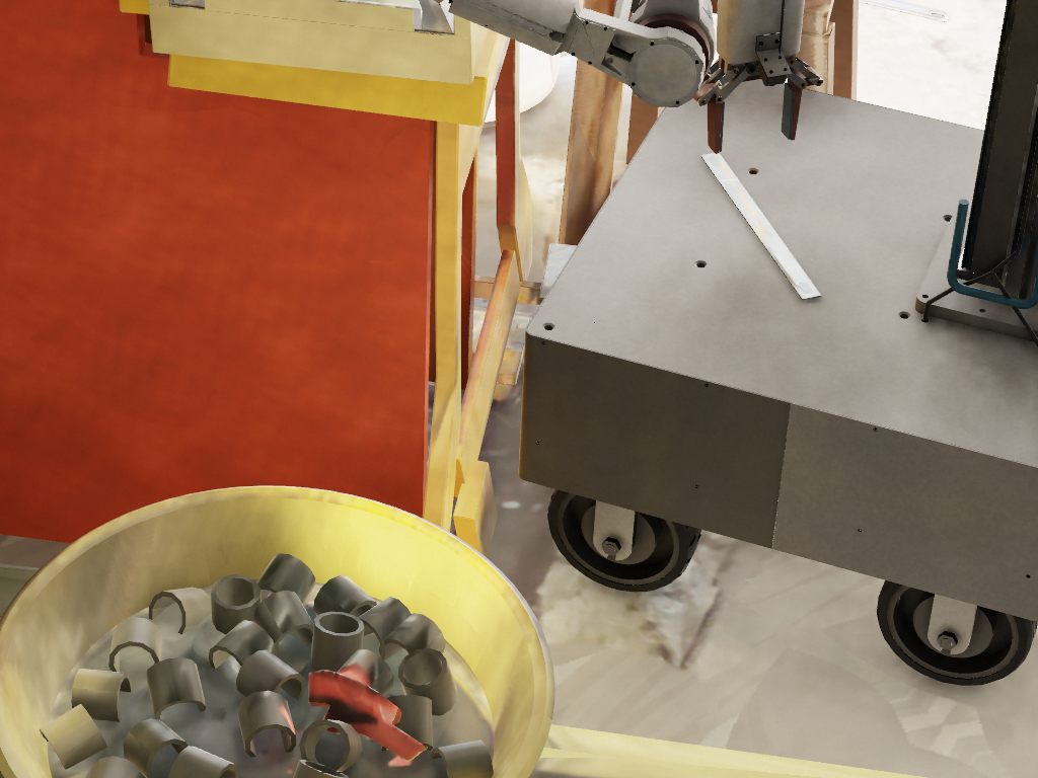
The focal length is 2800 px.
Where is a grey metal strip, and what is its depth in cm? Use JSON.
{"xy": [782, 250], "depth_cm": 293.7}
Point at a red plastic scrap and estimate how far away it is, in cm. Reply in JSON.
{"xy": [380, 720], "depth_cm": 199.2}
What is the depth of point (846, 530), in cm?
281.3
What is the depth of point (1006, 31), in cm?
266.2
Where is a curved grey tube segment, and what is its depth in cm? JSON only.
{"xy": [253, 717], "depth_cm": 198.5}
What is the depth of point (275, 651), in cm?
206.1
